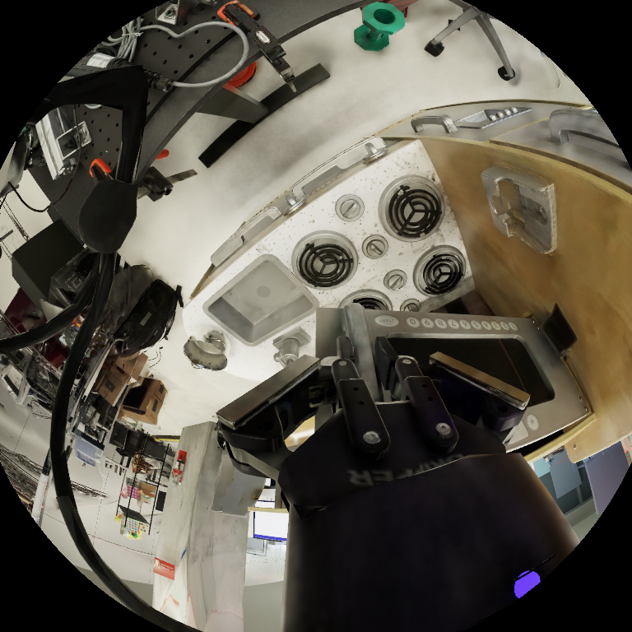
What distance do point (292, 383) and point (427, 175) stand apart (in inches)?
17.01

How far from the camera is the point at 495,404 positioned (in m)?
0.078

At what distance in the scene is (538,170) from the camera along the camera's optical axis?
4.28 inches

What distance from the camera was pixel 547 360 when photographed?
18.5cm

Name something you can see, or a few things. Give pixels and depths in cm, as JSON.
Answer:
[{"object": "bag", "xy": [126, 299], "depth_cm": 86.5}, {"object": "grey cable", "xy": [207, 83], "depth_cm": 14.2}]

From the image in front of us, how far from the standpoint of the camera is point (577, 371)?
15.2 cm

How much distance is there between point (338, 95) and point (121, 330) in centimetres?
144.4

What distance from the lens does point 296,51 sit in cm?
48.3

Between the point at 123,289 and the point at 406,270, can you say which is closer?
the point at 406,270

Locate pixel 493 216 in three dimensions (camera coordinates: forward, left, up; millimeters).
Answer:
(193, -191, 107)

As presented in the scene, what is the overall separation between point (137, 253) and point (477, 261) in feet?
4.837

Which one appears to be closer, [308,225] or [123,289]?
[308,225]

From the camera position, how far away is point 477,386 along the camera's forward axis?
0.092 metres

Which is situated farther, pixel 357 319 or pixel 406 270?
pixel 406 270

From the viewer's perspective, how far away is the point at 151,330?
1074 millimetres

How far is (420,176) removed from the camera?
13.62 inches

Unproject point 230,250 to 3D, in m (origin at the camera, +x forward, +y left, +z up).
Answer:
(0.594, 0.229, 0.174)

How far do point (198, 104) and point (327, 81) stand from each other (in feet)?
2.451
